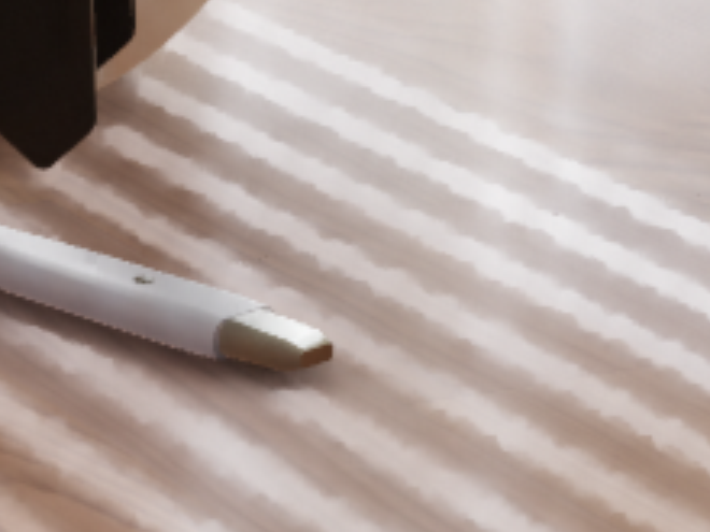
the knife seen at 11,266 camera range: 821 mm
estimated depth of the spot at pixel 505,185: 899 mm
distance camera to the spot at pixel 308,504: 732 mm
